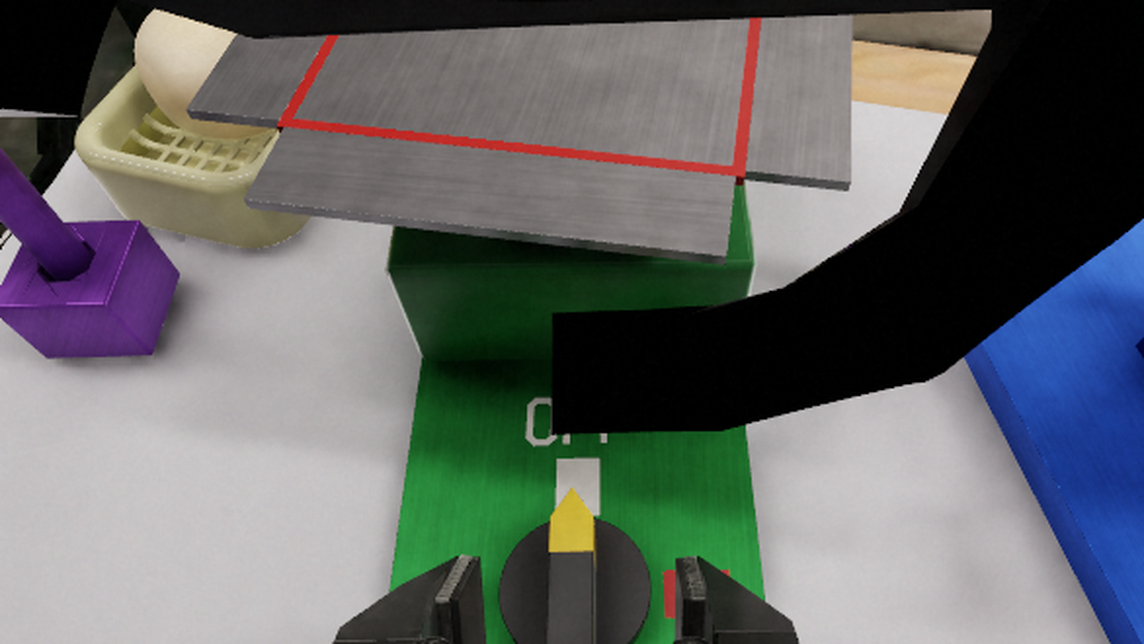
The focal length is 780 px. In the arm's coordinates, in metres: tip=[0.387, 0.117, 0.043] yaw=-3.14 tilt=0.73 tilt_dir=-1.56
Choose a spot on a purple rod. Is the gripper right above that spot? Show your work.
Purple rod: pixel (55, 241)
Going straight down, the gripper lands at: (584, 628)
Gap right in the image ≈ -0.180 m
Gap up in the image ≈ 0.123 m
Image right, in the arm's axes = (cos(yaw), sin(yaw)) = (cos(-3.14), sin(-3.14)) = (-1.000, -0.002)
Image up, in the arm's axes = (-sin(yaw), cos(yaw)) = (0.002, -1.000)
Move = gap right × image right + gap up × image up = -0.180 × (-1.000, -0.002) + 0.123 × (0.002, -1.000) = (0.180, -0.123) m
New position = tip + move = (0.387, 0.117) + (0.180, -0.123) = (0.567, -0.006) m
Distance to move = √(0.180² + (-0.123)²) = 0.218 m
Lined up (within 0.02 m)? 0.218 ≥ 0.02, so no
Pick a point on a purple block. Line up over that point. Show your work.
Purple block: pixel (69, 321)
Going straight down, the gripper lands at: (584, 628)
Gap right in the image ≈ -0.181 m
Gap up in the image ≈ 0.105 m
Image right, in the arm's axes = (cos(yaw), sin(yaw)) = (cos(-3.14), sin(-3.14)) = (-1.000, -0.002)
Image up, in the arm's axes = (-sin(yaw), cos(yaw)) = (0.002, -1.000)
Move = gap right × image right + gap up × image up = -0.181 × (-1.000, -0.002) + 0.105 × (0.002, -1.000) = (0.181, -0.105) m
New position = tip + move = (0.387, 0.117) + (0.181, -0.105) = (0.568, 0.012) m
Distance to move = √(0.181² + (-0.105)²) = 0.209 m
Lined up already (within 0.02 m)? 0.209 ≥ 0.02, so no
